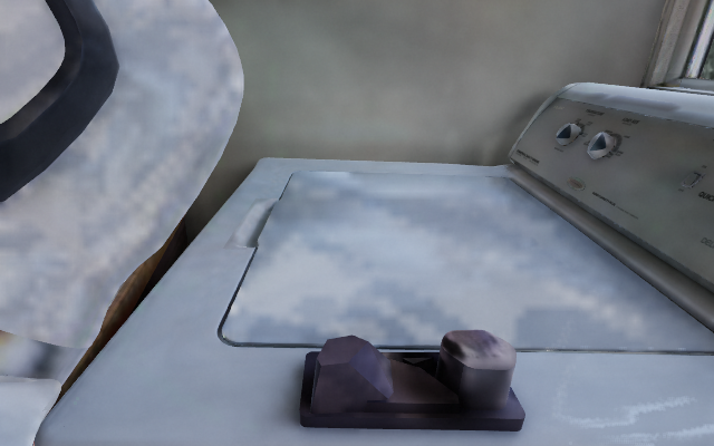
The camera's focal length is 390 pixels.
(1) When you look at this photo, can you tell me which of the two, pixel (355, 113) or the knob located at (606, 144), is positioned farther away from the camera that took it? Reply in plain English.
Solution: I think pixel (355, 113).
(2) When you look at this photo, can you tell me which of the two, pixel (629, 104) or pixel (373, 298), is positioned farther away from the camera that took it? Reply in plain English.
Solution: I think pixel (629, 104).
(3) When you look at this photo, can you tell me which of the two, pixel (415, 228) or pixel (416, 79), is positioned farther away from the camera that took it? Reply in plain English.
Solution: I think pixel (416, 79).
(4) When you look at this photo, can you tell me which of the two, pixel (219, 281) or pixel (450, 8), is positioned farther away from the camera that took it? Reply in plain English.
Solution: I think pixel (450, 8).
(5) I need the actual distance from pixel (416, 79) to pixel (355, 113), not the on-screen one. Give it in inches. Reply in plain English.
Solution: It's about 6.0 in.
